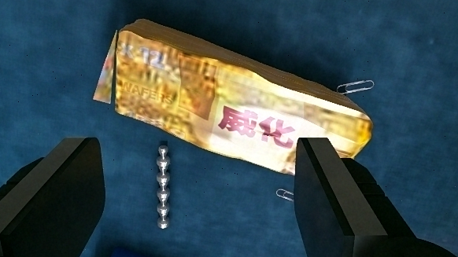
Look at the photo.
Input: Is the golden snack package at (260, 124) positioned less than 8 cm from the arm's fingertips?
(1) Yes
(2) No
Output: (2)
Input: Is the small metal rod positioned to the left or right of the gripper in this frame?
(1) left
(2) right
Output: (1)
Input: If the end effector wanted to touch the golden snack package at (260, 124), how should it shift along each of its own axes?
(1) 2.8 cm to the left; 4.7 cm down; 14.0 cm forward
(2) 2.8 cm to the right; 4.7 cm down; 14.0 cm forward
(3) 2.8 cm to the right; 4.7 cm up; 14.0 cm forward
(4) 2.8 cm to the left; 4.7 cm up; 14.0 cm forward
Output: (2)
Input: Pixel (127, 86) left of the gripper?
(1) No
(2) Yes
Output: (2)
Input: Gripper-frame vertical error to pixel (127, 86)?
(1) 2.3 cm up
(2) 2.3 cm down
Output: (2)
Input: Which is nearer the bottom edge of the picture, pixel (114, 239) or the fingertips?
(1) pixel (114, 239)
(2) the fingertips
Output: (1)
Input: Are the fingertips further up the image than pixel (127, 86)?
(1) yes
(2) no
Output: (2)
